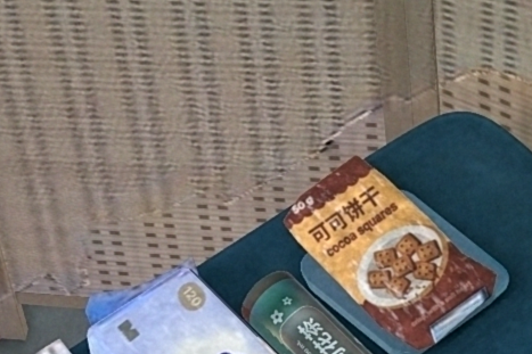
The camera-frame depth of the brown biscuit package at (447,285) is one hundred ninety-five centimetres.
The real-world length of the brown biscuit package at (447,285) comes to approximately seventeen centimetres.
